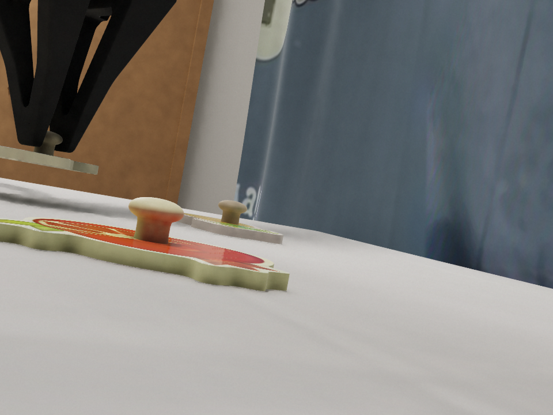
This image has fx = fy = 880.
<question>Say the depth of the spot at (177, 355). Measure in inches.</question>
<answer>3.8 inches.</answer>
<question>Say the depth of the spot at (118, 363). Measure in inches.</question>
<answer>3.4 inches.</answer>
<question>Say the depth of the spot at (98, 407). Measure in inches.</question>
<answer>2.8 inches.</answer>
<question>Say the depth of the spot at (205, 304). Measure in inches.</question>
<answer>5.6 inches.</answer>
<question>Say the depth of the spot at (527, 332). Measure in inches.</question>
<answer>7.6 inches.</answer>
